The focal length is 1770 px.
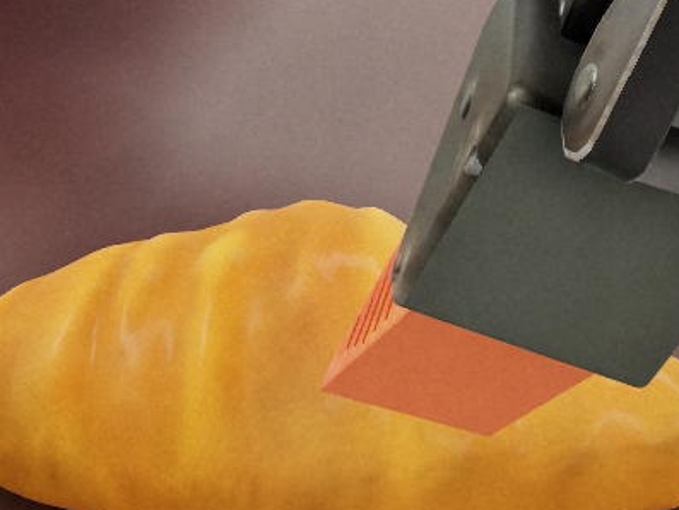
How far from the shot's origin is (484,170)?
18.5 cm

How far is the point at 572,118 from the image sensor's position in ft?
0.57

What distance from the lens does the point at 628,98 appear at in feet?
0.54

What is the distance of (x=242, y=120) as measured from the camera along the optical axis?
0.41m

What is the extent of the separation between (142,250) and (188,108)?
9.5 cm

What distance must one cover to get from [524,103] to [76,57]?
0.868 ft

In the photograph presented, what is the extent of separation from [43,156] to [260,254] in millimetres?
109

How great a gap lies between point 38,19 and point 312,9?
6.9 cm

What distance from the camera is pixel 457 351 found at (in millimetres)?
219

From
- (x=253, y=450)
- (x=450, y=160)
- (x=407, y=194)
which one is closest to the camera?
(x=450, y=160)

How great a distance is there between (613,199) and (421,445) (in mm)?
121

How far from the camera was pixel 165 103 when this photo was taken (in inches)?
16.31

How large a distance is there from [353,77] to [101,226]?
0.07 metres

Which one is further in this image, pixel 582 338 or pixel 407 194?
pixel 407 194

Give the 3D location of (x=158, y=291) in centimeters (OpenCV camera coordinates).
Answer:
(-3.2, 0.7, 31.4)

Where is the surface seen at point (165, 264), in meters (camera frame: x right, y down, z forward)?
(-0.032, 0.002, 0.320)

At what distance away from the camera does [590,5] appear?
0.18 metres

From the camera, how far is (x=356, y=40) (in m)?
0.43

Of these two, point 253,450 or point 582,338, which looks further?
point 253,450

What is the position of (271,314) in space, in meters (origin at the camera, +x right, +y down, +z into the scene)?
(-0.012, 0.010, 0.301)

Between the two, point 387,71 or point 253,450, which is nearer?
point 253,450

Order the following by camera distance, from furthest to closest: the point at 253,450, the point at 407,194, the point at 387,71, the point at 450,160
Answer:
the point at 387,71 > the point at 407,194 > the point at 253,450 > the point at 450,160

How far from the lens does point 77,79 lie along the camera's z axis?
1.384 feet
